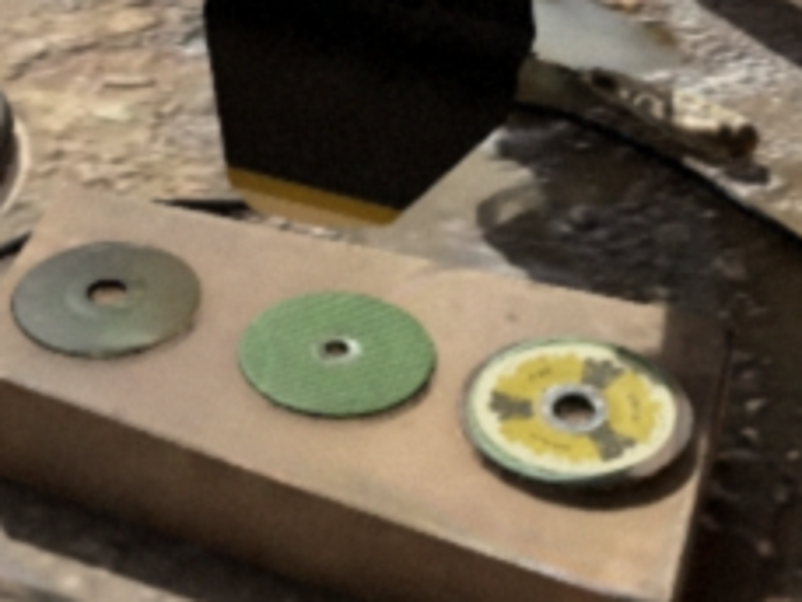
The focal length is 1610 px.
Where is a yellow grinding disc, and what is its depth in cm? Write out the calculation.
Location: (642, 428)
Opposite edges: (455, 413), (692, 413)
Apparent span = 692 - 455 = 237 px
Actual span ≈ 8.6 cm
Depth = focal length · actual span / apparent span = 1610 · 8.6 / 237 = 58.4 cm
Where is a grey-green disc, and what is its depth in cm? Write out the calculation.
Location: (99, 330)
Opposite edges: (11, 301), (199, 301)
Apparent span = 199 - 11 = 188 px
Actual span ≈ 7.3 cm
Depth = focal length · actual span / apparent span = 1610 · 7.3 / 188 = 62.5 cm
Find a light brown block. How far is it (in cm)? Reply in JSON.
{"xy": [379, 533], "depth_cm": 55.0}
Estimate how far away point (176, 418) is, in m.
0.58
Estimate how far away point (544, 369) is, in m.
0.60
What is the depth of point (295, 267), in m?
0.66
